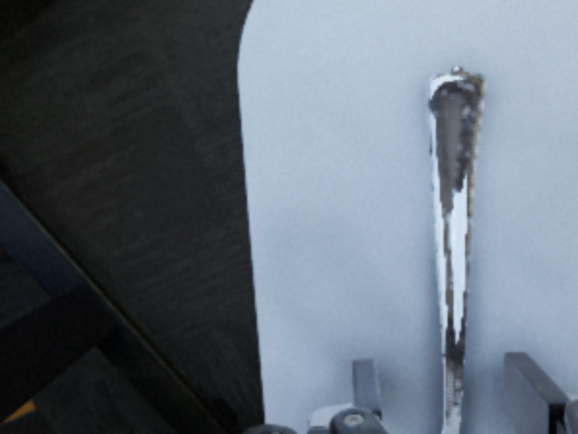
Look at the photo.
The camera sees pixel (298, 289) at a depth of 17 centimeters.
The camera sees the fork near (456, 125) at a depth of 15 centimeters.
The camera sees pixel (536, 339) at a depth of 16 centimeters.
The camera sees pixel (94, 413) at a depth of 87 centimeters.
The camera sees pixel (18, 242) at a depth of 76 centimeters.
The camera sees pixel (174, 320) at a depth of 84 centimeters.
